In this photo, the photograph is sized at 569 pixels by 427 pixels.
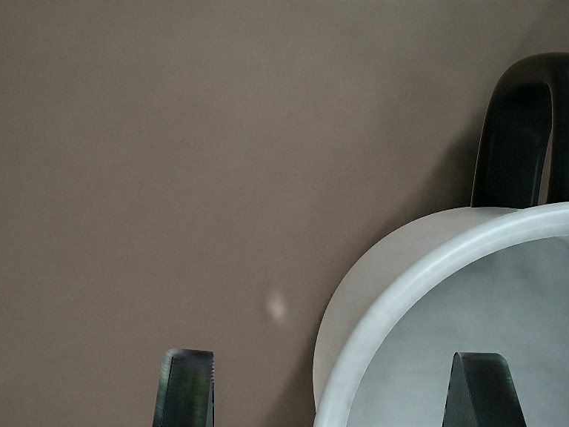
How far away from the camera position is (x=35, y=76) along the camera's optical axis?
230 millimetres

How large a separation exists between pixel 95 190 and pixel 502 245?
0.123 metres

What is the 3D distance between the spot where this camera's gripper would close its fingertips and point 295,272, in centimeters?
9.9

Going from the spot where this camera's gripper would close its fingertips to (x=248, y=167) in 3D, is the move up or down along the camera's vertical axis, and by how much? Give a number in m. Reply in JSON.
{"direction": "up", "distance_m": 0.042}

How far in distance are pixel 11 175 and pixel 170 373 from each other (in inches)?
5.09

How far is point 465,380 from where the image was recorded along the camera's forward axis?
123mm

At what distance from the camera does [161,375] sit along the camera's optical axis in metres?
0.121

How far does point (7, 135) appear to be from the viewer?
231 millimetres

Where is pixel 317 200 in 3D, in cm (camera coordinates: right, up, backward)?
(0.9, 0.4, -23.3)

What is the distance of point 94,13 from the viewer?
229 mm

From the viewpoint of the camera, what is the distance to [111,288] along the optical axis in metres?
0.233

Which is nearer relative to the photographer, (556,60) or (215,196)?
(556,60)

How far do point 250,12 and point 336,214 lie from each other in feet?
0.195

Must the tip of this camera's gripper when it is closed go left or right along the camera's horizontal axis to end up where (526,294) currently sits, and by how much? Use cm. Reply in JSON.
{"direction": "right", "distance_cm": 5.6}

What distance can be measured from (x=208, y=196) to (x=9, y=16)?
72 mm

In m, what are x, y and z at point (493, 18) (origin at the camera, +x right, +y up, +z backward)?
(0.056, 0.053, -0.231)

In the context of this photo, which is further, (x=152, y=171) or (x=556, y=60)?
(x=152, y=171)

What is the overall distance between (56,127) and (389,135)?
0.296 feet

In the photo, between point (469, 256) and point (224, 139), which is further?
point (224, 139)

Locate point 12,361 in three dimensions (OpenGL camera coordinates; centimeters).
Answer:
(-7.5, -4.1, -23.4)

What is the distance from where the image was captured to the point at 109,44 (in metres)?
0.230

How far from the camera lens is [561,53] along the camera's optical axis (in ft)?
0.553

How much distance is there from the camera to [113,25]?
9.03 inches

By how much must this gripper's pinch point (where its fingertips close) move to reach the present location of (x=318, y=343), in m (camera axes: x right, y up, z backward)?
(0.000, -0.003, -0.079)

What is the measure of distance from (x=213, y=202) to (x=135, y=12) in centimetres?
5.5
